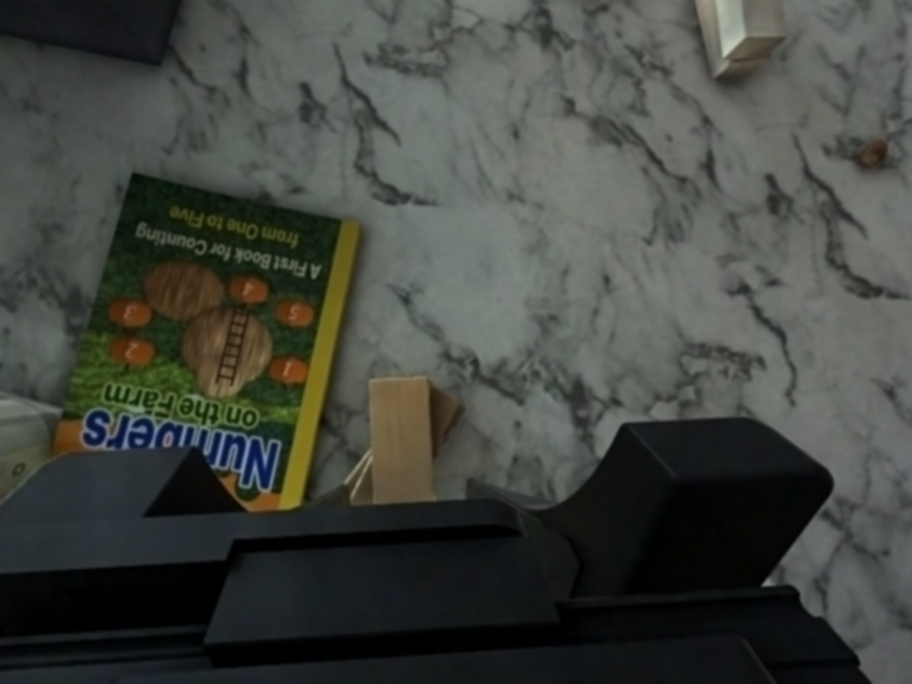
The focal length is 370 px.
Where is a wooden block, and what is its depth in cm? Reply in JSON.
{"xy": [394, 469], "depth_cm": 15.2}
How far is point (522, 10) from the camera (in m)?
0.241
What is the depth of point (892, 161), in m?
0.239
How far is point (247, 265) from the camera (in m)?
0.211
